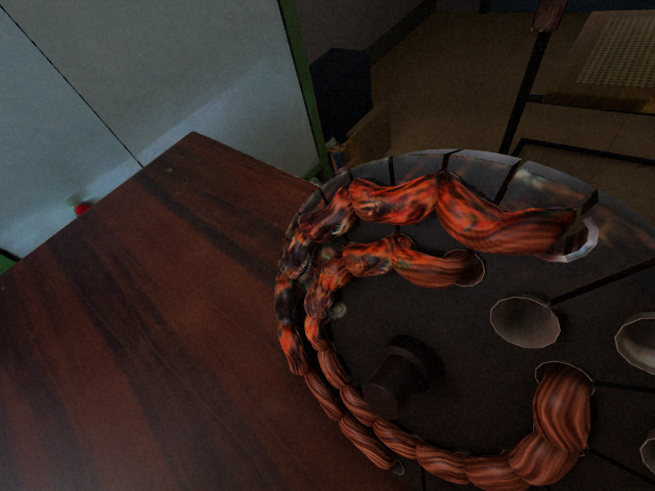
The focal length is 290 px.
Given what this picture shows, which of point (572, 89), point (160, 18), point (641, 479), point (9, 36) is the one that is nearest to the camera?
point (641, 479)

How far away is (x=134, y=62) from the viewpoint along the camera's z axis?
57.3 centimetres

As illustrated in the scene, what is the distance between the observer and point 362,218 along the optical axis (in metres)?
0.090

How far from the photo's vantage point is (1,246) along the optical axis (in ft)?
1.700

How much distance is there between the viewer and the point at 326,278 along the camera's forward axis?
0.101 m

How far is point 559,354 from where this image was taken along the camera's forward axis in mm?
74

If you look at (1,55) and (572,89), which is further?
(572,89)

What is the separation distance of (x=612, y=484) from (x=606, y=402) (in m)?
0.023

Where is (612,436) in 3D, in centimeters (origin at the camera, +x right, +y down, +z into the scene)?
(6.5, 4.4, 7.2)

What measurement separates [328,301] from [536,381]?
2.45 inches

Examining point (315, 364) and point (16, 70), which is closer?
point (315, 364)

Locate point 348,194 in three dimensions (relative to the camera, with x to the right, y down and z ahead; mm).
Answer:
(6, -16, 91)

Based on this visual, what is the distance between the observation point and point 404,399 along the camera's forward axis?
0.275ft

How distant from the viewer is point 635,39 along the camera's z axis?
30.15 inches

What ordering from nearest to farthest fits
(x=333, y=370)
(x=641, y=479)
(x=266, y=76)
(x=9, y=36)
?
(x=641, y=479) → (x=333, y=370) → (x=9, y=36) → (x=266, y=76)

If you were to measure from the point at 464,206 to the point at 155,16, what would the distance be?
77.8 centimetres

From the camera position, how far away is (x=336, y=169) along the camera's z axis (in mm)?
1270

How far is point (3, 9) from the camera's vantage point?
0.419m

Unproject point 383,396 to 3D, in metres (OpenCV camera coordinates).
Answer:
(0.015, 0.042, 0.083)

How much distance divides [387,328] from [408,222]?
0.138 ft

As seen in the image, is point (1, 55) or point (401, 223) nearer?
point (401, 223)

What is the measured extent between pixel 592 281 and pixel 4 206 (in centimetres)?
79.3
